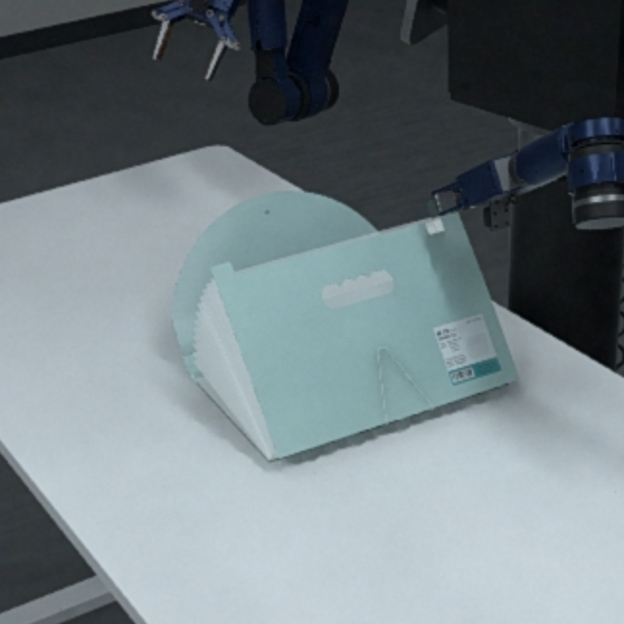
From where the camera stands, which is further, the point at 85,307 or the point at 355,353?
the point at 85,307

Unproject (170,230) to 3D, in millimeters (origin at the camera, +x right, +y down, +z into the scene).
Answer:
(-229, -132, 2266)

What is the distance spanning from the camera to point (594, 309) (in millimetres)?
1964

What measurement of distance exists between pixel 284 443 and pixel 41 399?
37.5cm

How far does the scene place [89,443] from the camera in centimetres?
171.1

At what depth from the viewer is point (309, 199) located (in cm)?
192.7

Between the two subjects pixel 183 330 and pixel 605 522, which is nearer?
pixel 605 522

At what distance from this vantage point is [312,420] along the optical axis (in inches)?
64.68

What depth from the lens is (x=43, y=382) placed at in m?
1.85

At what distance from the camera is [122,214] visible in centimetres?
233.3

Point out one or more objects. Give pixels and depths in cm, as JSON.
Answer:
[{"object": "light teal accordion folder", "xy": [351, 336], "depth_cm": 168.7}]

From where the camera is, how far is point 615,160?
1.43 metres

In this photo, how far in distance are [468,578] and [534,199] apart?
0.64m

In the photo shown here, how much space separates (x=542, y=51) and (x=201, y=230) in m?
0.69

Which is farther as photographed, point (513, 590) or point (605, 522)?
point (605, 522)

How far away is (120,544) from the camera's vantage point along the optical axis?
1526 mm

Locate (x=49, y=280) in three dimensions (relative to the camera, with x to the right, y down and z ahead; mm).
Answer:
(-402, -49, 2127)

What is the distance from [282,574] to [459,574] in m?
0.18
